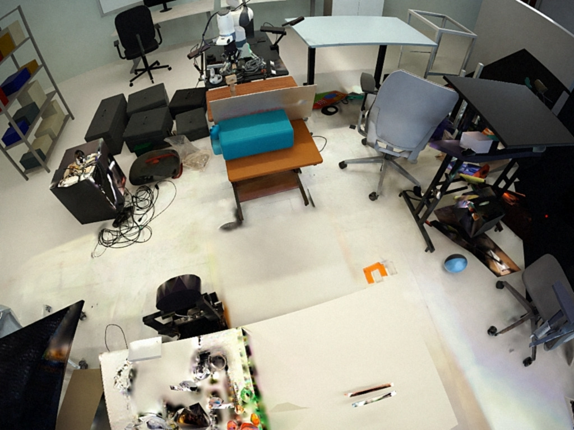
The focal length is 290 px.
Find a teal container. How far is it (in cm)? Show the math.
Position in the image: (235, 131)
Edge pixels: (211, 143), (291, 126)
Span in the image = sqrt((291 - 211)^2 + (143 - 126)^2) = 82 px
Physical span ≈ 45.9 cm
Distance = focal length * physical span / span in the image = 290 * 45.9 / 82 = 162.3 cm
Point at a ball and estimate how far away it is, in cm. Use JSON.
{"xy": [454, 262], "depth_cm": 169.2}
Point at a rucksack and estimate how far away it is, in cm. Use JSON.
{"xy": [166, 162], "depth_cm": 221.6}
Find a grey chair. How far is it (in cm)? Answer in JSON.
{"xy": [394, 113], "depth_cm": 155.9}
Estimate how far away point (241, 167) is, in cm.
153.6
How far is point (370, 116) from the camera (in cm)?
169.2
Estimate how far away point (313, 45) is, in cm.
195.8
